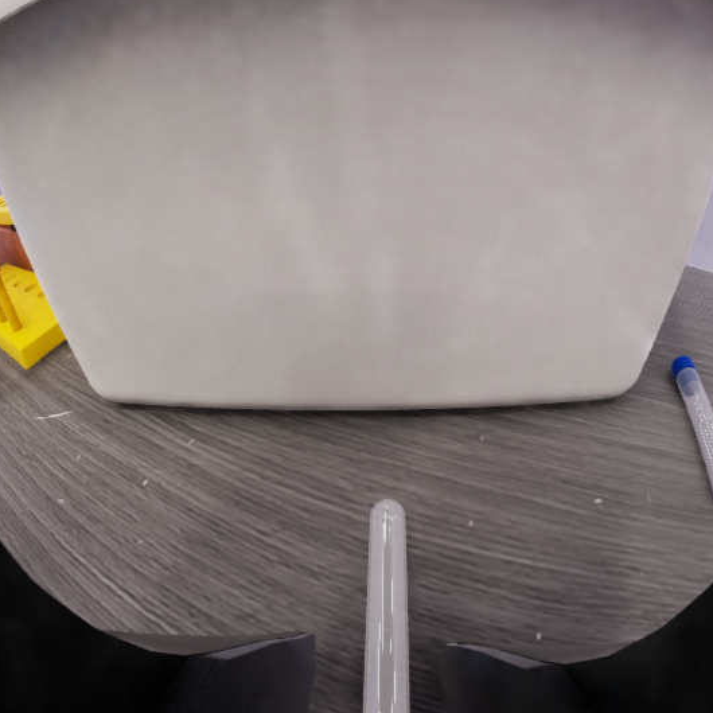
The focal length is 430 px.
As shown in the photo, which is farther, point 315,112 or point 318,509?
point 318,509

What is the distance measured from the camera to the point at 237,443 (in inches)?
6.73

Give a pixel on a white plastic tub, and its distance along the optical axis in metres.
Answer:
[537, 144], 0.099 metres

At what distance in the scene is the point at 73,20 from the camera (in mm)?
75

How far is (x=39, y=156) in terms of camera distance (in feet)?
0.34

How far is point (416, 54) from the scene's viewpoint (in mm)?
86

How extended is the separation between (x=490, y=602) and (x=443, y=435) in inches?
2.83

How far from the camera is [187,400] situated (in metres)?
0.17

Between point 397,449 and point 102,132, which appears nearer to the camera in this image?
point 102,132

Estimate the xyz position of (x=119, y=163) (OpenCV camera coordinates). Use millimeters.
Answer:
(-74, -58, 107)

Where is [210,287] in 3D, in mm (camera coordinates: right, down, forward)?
(-49, -23, 137)

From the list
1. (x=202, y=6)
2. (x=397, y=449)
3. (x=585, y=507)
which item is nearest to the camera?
(x=202, y=6)

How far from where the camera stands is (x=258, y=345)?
15.2 cm

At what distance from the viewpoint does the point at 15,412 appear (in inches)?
7.38

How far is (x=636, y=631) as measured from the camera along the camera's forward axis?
0.09 meters

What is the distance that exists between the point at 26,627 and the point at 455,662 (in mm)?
79

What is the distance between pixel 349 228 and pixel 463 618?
12.2 cm

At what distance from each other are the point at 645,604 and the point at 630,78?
0.16 meters
